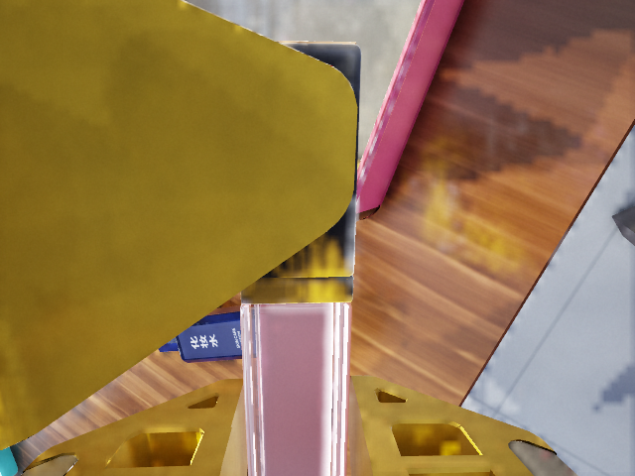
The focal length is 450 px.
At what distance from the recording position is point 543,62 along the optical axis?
187 mm

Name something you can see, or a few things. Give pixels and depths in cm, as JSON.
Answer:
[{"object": "pink lip gloss tube", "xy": [315, 344], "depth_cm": 7.2}]

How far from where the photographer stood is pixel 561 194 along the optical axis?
0.194m

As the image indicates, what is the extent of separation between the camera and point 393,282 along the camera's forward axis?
231 millimetres

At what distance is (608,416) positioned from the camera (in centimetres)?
89.5

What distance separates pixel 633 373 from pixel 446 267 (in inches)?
34.63

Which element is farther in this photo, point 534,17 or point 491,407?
point 491,407

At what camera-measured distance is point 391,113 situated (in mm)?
168

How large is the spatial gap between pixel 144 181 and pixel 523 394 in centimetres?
107.9

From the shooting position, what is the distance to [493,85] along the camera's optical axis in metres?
0.196

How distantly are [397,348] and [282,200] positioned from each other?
21.1 cm

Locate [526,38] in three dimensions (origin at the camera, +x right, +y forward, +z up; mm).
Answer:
(88, 188, 84)

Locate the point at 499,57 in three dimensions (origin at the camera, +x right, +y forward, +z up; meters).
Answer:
(0.078, 0.193, 0.078)

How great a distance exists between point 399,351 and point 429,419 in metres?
0.172

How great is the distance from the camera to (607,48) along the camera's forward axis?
0.178m

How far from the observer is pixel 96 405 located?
0.344 metres

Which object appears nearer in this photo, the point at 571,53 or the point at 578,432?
the point at 571,53

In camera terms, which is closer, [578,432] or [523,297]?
[523,297]
